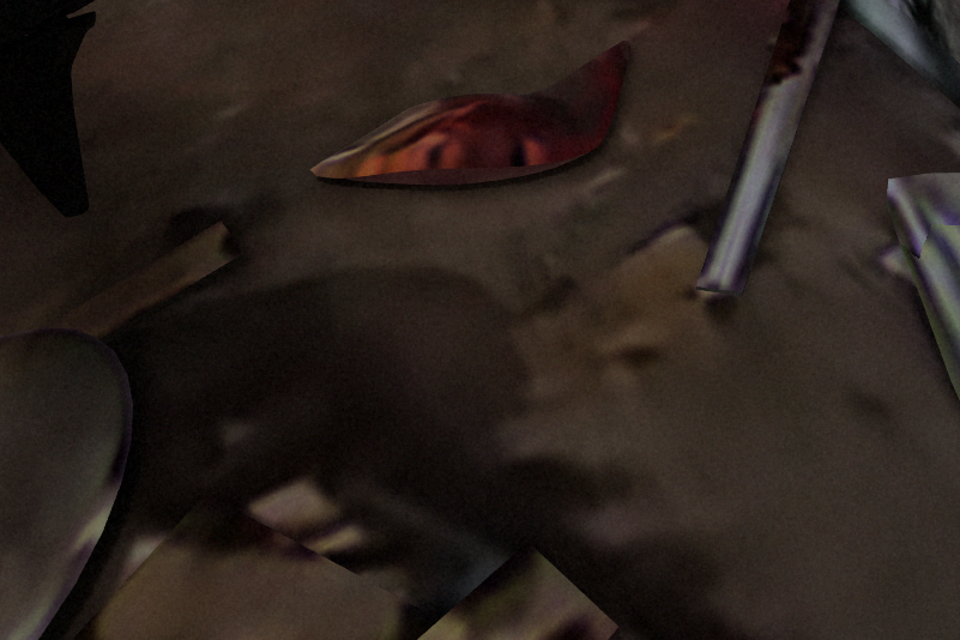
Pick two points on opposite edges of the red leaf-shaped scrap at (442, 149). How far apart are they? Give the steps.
Real size: about 16.0 cm
Endpoints: (347, 179), (619, 94)
Apparent size = sqrt((619 - 347)^2 + (179 - 94)^2) = 285 px
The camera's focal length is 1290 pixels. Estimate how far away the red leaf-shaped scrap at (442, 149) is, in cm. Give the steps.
Distance from the camera = focal length * real size / apparent size = 1290 * 16.0 / 285 = 72.4 cm
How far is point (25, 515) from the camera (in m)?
0.559
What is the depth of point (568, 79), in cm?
74.0
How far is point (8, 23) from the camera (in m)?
0.404
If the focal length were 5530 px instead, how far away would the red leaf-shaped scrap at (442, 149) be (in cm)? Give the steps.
Distance from the camera = focal length * real size / apparent size = 5530 * 16.0 / 285 = 310.5 cm
